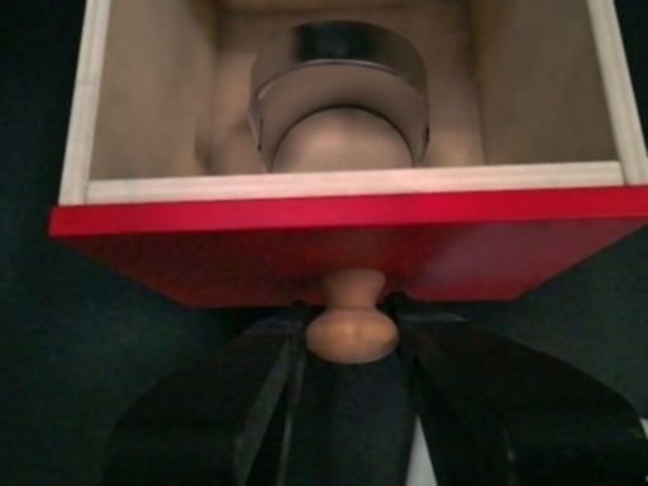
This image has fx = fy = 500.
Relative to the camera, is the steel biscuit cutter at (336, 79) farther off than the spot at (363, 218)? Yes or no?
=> yes
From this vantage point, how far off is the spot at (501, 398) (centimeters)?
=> 7.6
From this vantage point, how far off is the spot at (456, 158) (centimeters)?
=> 18.7
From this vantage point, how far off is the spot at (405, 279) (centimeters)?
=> 13.8
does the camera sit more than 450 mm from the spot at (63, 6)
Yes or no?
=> no
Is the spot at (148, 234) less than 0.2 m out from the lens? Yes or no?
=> yes
